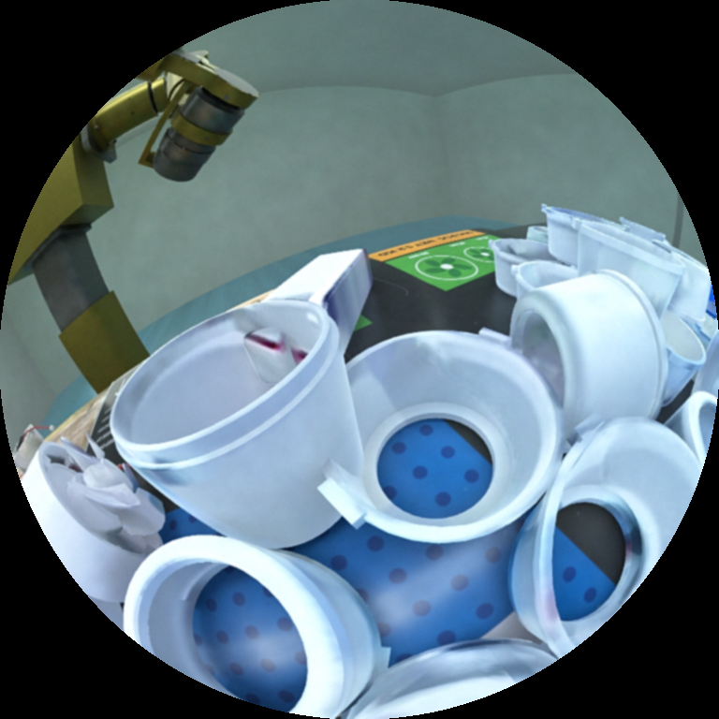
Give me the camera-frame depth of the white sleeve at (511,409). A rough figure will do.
approx. 2 in
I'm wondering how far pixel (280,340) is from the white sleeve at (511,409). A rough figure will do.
approx. 3 in
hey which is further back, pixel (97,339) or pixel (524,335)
pixel (97,339)
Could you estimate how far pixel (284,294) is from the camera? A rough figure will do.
approx. 4 in
